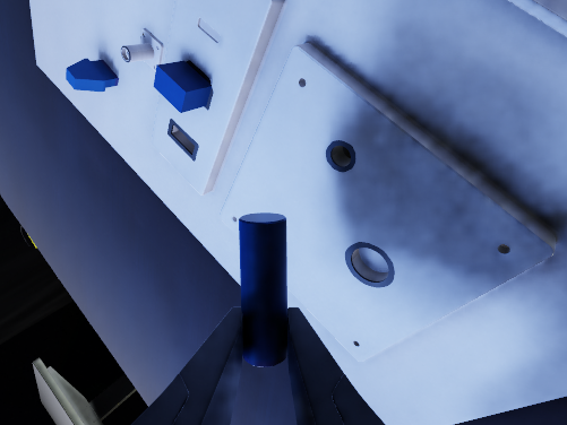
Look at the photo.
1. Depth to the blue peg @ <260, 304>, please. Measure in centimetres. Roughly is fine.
11 cm
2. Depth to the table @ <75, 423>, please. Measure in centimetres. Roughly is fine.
134 cm
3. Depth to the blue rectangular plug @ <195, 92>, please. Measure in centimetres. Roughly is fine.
16 cm
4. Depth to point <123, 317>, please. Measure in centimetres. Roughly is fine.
46 cm
